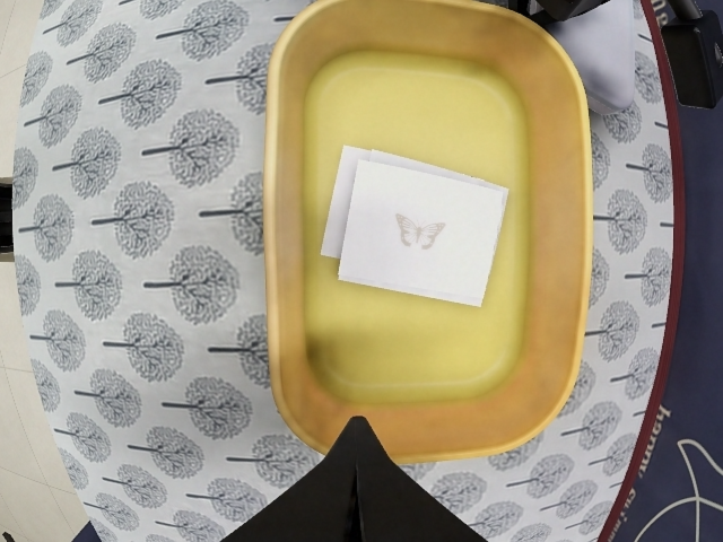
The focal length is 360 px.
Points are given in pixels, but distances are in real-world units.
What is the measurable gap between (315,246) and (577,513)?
37.0 cm

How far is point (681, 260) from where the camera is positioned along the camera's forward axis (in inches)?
9.49

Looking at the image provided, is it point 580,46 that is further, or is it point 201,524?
point 201,524

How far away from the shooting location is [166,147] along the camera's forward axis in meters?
0.206

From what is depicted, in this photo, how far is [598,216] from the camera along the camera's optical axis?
22.9 cm

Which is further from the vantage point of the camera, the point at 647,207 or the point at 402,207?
the point at 647,207

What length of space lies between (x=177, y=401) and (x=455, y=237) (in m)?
0.222

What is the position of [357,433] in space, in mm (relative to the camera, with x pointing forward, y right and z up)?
(90, -1, -43)

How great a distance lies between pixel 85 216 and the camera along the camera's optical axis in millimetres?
206

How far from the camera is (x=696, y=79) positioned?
9.6 cm

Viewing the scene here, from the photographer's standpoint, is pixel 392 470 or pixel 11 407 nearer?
pixel 392 470

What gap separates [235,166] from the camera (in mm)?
211

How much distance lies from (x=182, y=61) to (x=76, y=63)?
10.5 cm

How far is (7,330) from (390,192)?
5.256 feet

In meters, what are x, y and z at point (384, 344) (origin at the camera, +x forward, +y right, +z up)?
(0.227, 0.015, -0.047)

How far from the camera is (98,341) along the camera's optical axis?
0.716ft

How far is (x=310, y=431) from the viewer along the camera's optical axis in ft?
0.562
